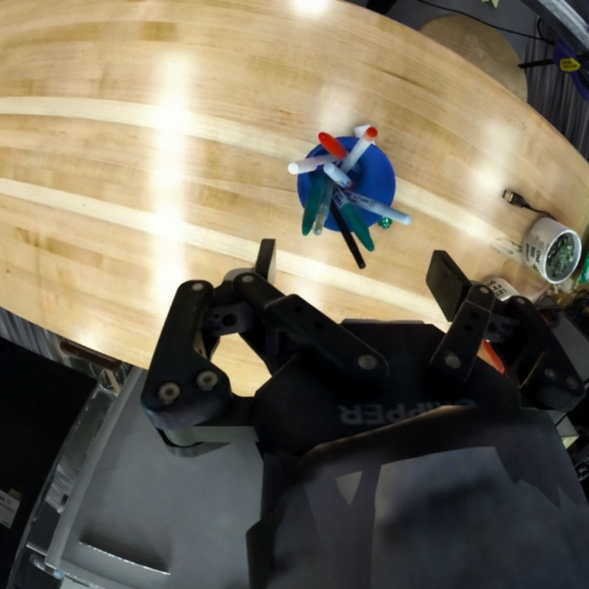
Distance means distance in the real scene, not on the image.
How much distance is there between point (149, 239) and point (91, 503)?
1058 millimetres

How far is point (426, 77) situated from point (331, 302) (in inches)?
12.06

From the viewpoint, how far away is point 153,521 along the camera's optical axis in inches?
35.03

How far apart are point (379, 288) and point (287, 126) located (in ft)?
0.760

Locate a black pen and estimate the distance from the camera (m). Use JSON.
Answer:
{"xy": [343, 228], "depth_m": 0.242}

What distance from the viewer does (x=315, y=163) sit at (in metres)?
0.216

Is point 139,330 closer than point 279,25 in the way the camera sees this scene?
No

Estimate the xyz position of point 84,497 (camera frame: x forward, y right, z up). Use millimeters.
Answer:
(730, -751, -726)

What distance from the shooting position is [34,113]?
25.7 cm

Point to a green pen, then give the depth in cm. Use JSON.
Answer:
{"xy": [316, 182], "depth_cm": 25.2}

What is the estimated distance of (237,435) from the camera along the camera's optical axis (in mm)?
74

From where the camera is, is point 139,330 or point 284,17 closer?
point 284,17

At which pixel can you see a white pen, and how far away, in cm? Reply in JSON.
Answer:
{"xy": [360, 147], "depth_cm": 19.3}

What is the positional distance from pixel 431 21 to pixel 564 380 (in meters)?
0.739

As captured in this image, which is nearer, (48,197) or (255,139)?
(255,139)

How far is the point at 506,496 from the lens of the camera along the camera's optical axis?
27mm

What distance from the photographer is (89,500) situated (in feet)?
2.418

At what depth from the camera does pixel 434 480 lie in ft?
0.105

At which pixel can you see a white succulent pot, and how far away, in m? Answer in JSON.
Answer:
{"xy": [563, 253], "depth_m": 0.291}

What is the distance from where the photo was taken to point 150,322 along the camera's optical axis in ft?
1.393

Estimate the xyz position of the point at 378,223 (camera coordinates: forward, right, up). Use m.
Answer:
(0.332, 0.096, 0.081)
